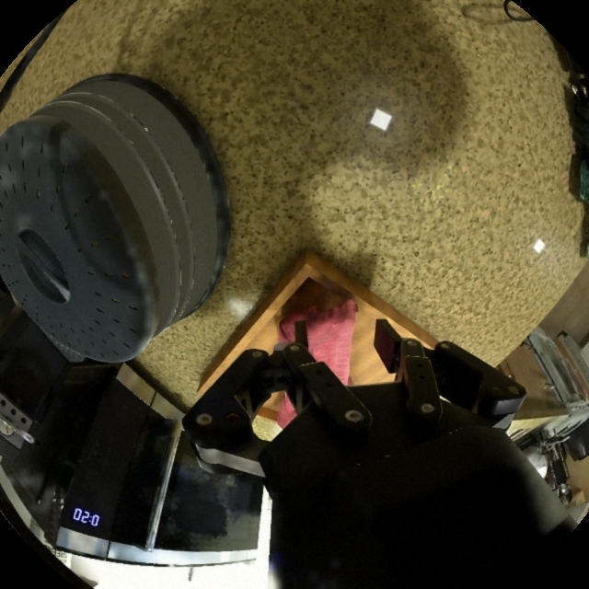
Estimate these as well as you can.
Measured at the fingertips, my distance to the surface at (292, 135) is 0.137 m.
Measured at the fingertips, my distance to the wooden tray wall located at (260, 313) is 0.075 m.
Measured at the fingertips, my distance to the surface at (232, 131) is 0.157 m.
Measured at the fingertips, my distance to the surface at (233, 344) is 0.125 m.
